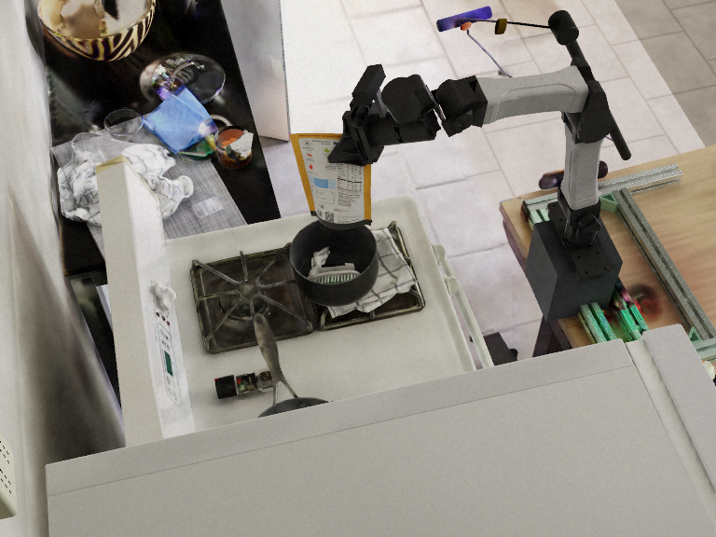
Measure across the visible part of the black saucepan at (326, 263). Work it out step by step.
Physical span ≈ 16.8 cm
Edges: (290, 263), (378, 263)
Apparent span = 378 − 290 = 88 px
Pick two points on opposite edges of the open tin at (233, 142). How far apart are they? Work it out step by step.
Physical span ≈ 10.3 cm
Edges: (233, 126), (233, 168)
Apparent span = 168 − 126 = 42 px
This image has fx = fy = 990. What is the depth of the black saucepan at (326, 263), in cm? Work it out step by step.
Distance from the camera = focal length × physical span / apparent span = 990 × 16.8 / 88 = 189.0 cm
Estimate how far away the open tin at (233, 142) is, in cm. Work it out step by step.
Distance from the camera = focal length × physical span / apparent span = 990 × 10.3 / 42 = 242.8 cm
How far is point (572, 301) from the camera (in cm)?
208.3
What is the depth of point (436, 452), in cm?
107.6
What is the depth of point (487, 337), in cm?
284.0
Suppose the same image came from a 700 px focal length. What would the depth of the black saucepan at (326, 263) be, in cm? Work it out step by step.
Distance from the camera = focal length × physical span / apparent span = 700 × 16.8 / 88 = 133.6 cm
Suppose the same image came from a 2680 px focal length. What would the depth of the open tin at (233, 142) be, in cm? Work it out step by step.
Distance from the camera = focal length × physical span / apparent span = 2680 × 10.3 / 42 = 657.2 cm
